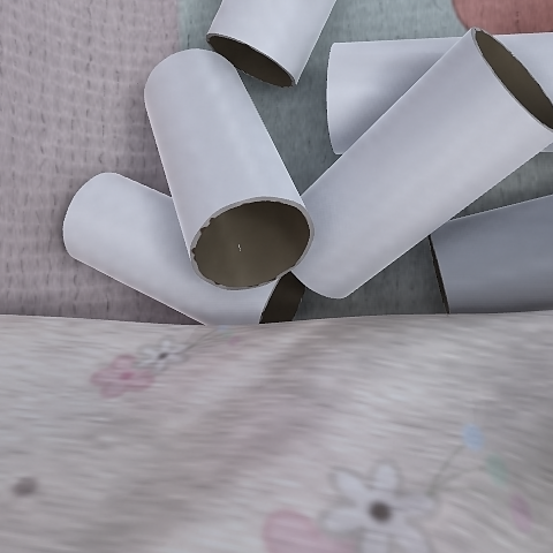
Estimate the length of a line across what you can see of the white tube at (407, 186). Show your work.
Actual size ≈ 10.7 cm
Edges: (305, 285), (528, 70)
Size in the image = √((528 − 305)² + (285 − 70)²) = 310 px
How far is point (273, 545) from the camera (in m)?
0.129
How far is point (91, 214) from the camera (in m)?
0.241
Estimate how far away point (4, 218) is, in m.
0.252
